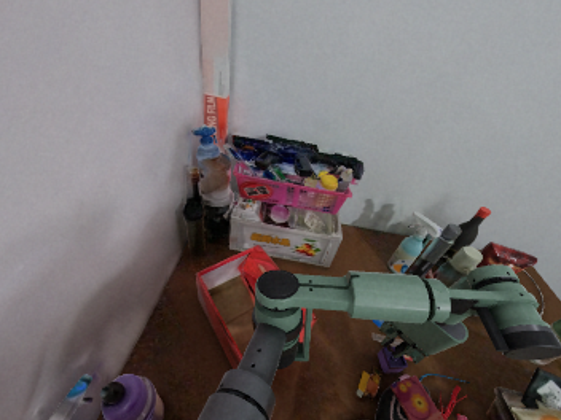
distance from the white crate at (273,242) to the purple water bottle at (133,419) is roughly 52 centimetres
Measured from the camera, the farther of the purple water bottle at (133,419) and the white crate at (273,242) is the white crate.
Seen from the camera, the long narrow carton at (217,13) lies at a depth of 59 centimetres.
